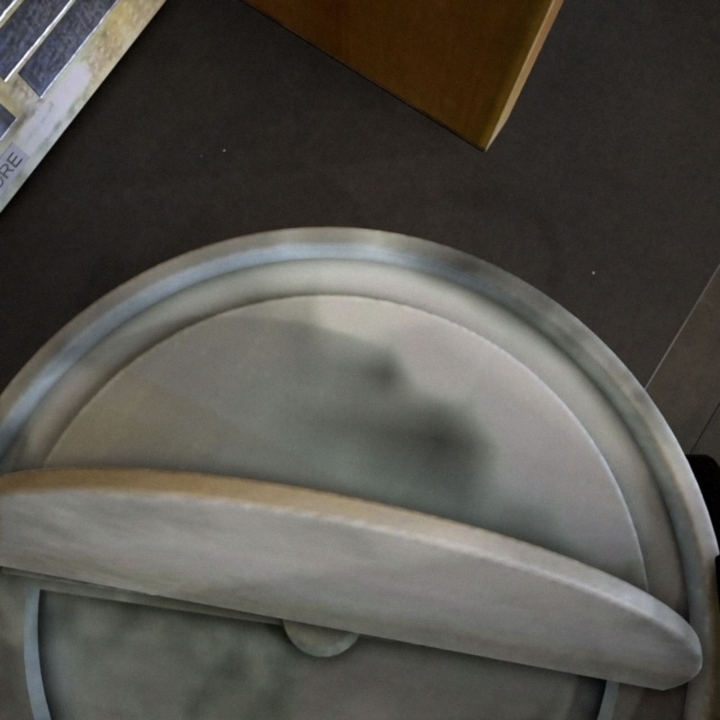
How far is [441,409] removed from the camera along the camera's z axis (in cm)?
6.2

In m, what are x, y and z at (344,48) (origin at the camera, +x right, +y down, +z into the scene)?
(-0.007, -0.141, 0.274)

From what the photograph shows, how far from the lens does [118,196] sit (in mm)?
276

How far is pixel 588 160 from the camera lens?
11.05 inches

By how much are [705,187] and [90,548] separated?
0.309 meters

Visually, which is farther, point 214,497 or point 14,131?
point 14,131

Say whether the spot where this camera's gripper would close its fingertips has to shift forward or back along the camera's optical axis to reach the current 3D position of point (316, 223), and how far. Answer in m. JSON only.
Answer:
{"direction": "forward", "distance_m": 0.190}

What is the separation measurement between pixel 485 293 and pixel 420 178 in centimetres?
22.8

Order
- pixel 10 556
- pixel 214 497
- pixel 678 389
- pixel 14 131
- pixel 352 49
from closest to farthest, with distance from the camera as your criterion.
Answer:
1. pixel 214 497
2. pixel 10 556
3. pixel 14 131
4. pixel 352 49
5. pixel 678 389

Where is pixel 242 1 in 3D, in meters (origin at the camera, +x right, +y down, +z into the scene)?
(-0.056, -0.171, 0.289)

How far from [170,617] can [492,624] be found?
0.120 feet

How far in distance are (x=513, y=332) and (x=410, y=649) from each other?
35 mm

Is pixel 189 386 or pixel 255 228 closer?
pixel 189 386

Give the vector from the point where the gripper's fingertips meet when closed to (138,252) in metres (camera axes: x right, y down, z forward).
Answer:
(-0.096, -0.061, 0.188)

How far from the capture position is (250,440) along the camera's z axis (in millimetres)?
61

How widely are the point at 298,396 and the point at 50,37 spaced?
9.66 inches

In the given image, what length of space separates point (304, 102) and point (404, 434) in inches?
10.15

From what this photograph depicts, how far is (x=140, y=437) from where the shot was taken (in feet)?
0.201

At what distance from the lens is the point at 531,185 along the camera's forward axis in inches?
10.98

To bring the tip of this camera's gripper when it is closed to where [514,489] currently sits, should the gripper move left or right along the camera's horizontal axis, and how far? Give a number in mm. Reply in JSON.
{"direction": "right", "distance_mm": 19}

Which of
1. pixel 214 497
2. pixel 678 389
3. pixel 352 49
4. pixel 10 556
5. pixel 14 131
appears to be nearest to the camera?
pixel 214 497

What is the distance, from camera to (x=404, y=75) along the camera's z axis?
26.5 cm

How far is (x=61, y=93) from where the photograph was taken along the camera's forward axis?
0.846 feet

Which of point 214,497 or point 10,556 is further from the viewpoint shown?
point 10,556

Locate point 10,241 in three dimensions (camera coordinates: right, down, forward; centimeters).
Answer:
(-15.7, -5.3, 27.3)

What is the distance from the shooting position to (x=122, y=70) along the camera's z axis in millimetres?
285

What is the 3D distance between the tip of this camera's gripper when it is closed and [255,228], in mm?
208
